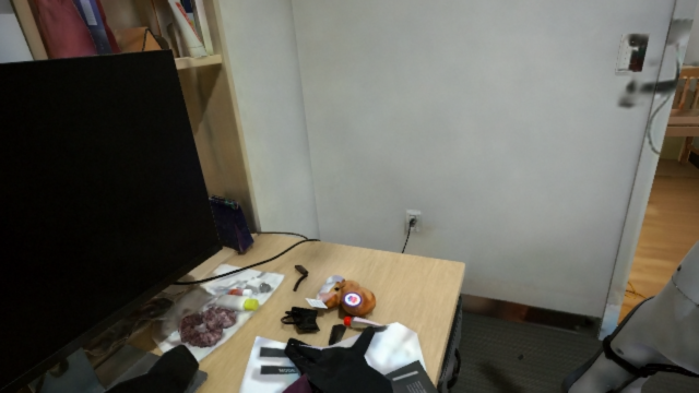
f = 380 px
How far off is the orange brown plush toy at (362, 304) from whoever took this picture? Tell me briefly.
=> About 72.8 cm.
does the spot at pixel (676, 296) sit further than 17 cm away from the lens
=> yes
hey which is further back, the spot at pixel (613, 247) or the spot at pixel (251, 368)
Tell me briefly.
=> Farther: the spot at pixel (613, 247)
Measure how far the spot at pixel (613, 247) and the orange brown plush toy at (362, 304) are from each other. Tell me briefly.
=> Approximately 123.1 cm.
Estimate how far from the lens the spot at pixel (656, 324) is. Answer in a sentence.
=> It's about 41.4 cm away.
